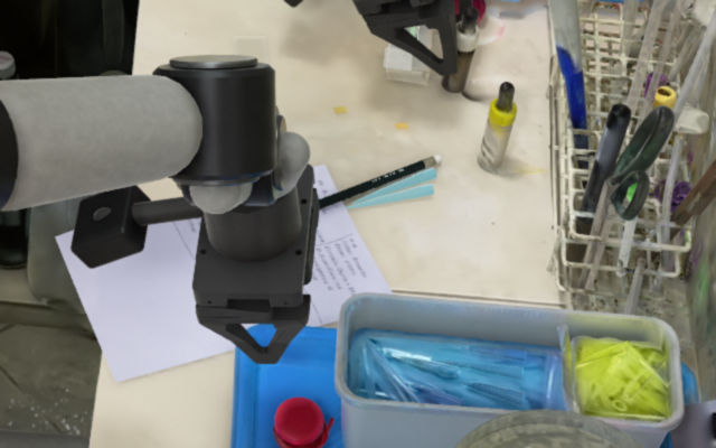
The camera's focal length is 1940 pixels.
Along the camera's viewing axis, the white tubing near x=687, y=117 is 4.4 ft out.
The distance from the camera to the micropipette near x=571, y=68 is 4.5 ft.
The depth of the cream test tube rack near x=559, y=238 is 4.6 ft.
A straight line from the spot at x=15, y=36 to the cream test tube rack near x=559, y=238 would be 4.6 ft long.
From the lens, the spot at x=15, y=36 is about 8.7 ft away.
